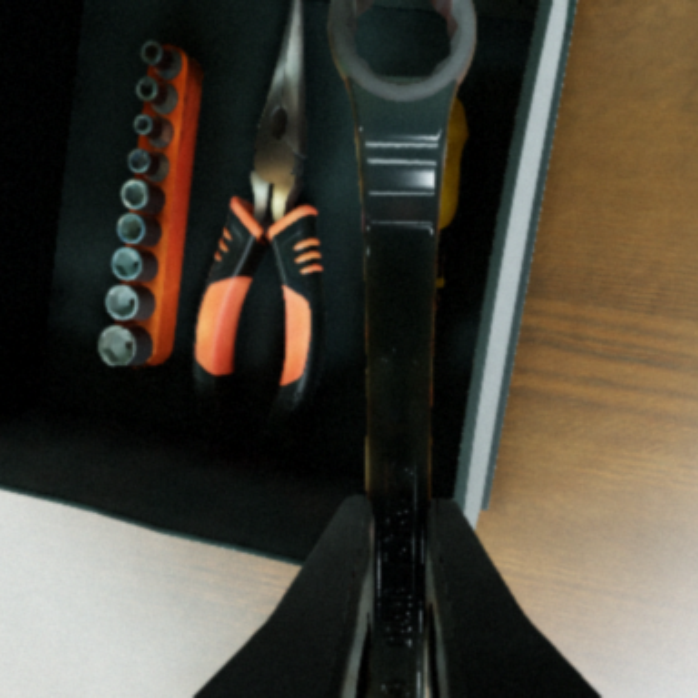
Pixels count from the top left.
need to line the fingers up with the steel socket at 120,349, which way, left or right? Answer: Left.
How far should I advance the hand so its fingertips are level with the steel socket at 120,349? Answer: ~14.0 cm.
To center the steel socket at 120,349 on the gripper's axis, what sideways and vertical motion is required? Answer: 10.9 cm left and 3.9 cm down.
